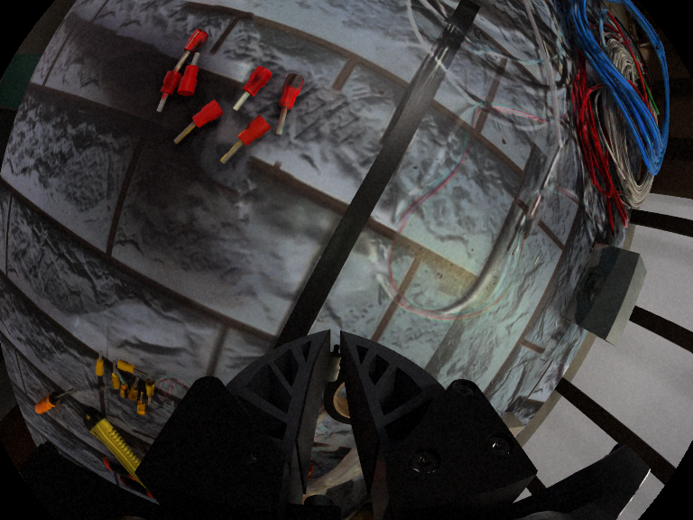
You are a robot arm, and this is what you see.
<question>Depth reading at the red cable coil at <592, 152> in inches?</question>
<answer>6.6in.</answer>
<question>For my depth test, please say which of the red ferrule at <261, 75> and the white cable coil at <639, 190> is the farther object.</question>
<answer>The white cable coil.</answer>
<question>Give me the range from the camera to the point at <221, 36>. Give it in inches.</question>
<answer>4.5in.</answer>
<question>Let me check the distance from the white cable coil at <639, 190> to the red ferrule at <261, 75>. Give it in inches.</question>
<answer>16.8in.</answer>
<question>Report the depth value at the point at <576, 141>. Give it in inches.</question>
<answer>6.7in.</answer>
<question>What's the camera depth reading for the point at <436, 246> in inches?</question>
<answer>6.6in.</answer>
